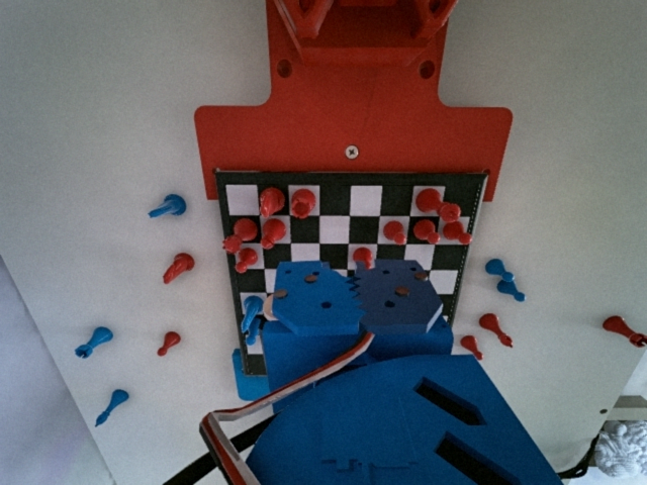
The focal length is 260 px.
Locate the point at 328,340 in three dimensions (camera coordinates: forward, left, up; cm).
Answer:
(7.8, -0.1, -3.0)

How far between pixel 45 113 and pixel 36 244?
107 millimetres

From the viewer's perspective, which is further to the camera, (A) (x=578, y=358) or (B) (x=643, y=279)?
(A) (x=578, y=358)

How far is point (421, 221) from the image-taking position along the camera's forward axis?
7.27 inches

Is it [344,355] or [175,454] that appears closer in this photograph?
[344,355]

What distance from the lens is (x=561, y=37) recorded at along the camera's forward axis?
16.0 cm

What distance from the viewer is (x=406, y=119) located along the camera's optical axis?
0.17 m

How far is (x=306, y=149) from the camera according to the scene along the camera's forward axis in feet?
0.58

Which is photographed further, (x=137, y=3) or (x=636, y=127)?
(x=636, y=127)

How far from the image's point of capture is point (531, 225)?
20.5 cm

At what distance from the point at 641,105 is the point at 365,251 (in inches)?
8.25

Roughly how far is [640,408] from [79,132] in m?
2.13

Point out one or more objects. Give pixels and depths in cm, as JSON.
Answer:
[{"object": "blue pawn", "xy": [504, 287], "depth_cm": 21.9}, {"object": "red pawn", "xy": [391, 233], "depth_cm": 17.9}, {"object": "blue rook", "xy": [98, 332], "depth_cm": 23.9}, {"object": "red knight", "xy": [269, 205], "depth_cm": 15.8}]

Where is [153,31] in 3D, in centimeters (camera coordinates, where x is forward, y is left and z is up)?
(16.0, 10.6, 13.1)

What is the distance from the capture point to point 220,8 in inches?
6.12

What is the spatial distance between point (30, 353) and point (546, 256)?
18.64 inches

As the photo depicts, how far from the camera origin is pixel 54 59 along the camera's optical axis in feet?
0.54

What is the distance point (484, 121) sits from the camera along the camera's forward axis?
169mm
